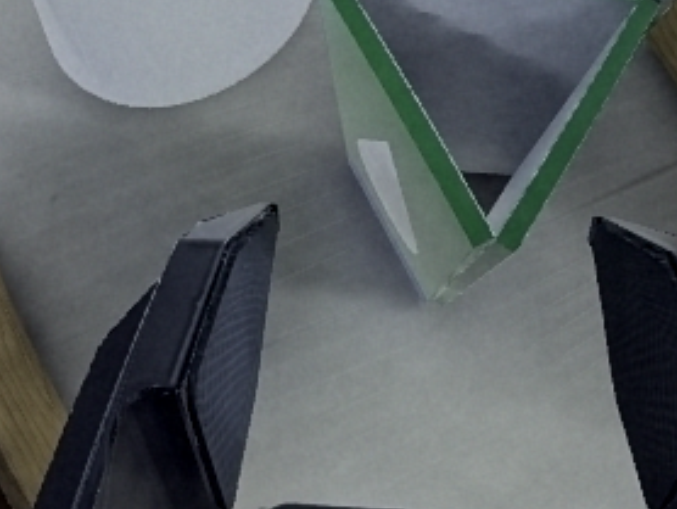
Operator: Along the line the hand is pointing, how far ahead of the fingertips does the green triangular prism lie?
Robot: 14 millimeters
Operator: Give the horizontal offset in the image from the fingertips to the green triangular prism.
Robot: Right: 11 millimeters
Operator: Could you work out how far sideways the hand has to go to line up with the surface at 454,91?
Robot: Right: 3 millimeters
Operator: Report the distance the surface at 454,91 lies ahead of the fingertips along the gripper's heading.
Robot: 18 millimeters
